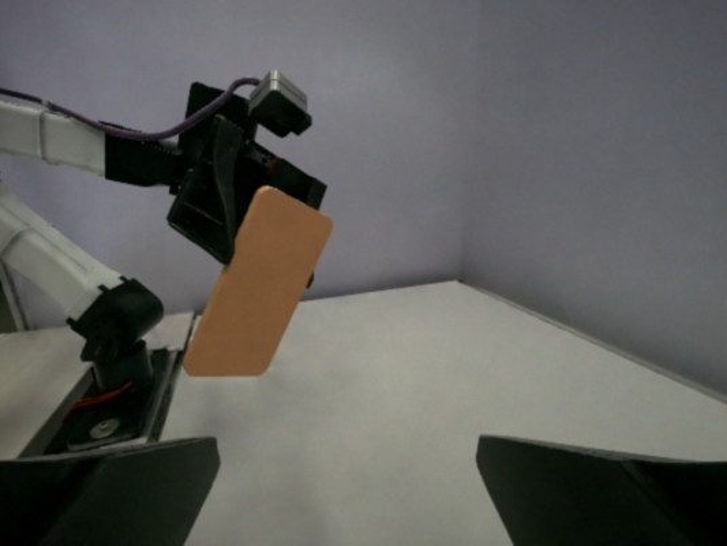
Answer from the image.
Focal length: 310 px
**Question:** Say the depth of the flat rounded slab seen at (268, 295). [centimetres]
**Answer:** About 25.6cm.

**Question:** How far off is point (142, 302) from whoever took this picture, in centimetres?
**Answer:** About 39.6cm.

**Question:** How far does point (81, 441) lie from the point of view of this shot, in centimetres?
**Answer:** About 33.2cm.

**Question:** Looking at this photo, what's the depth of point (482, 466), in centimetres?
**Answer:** About 10.4cm.

